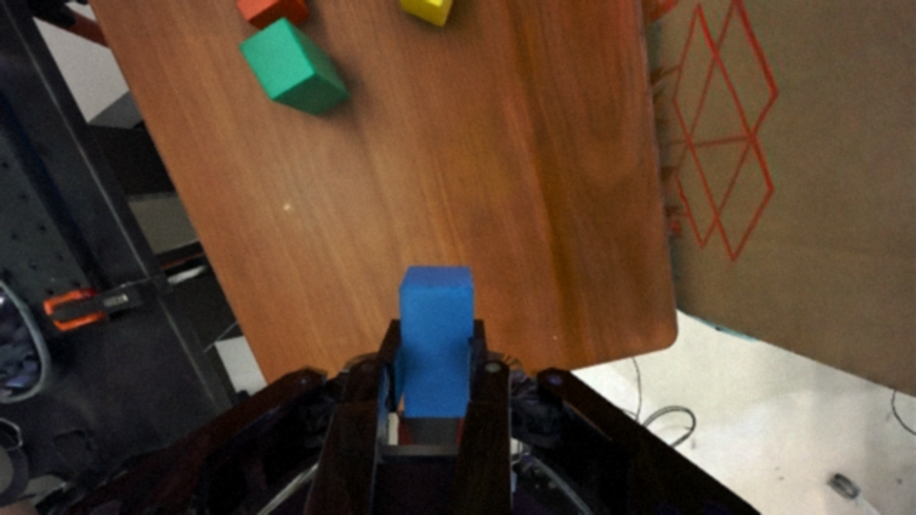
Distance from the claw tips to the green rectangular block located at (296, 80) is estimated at 14.7 cm.
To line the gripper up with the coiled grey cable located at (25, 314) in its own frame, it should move 35.2 cm to the left and 4.3 cm down.
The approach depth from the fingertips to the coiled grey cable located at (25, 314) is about 12.2 cm.
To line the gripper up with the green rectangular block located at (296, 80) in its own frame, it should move 7.3 cm to the left and 11.8 cm up.
